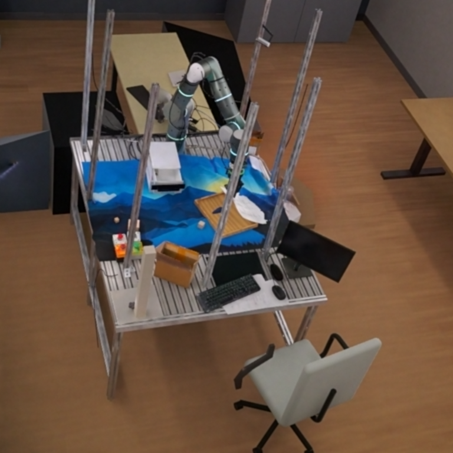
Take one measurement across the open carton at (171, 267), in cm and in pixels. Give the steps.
Physical size ≈ 20.8 cm
Opposite edges: (167, 281), (180, 246)
Apparent size = √((180 − 167)² + (281 − 246)²) = 37 px
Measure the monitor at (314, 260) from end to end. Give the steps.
Physical size ≈ 40.0 cm
Opposite edges: (279, 243), (343, 275)
Apparent size = √((343 − 279)² + (275 − 243)²) = 72 px
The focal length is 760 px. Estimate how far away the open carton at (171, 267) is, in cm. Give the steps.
Depth = focal length × physical size / apparent size = 760 × 20.8 / 37 = 427.2 cm
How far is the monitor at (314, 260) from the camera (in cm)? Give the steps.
Depth = focal length × physical size / apparent size = 760 × 40.0 / 72 = 422.2 cm
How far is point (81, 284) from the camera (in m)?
4.975
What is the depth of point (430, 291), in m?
5.494
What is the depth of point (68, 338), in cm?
466.0
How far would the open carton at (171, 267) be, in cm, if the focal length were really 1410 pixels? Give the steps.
Depth = focal length × physical size / apparent size = 1410 × 20.8 / 37 = 792.6 cm
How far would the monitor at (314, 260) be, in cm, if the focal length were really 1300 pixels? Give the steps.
Depth = focal length × physical size / apparent size = 1300 × 40.0 / 72 = 722.2 cm
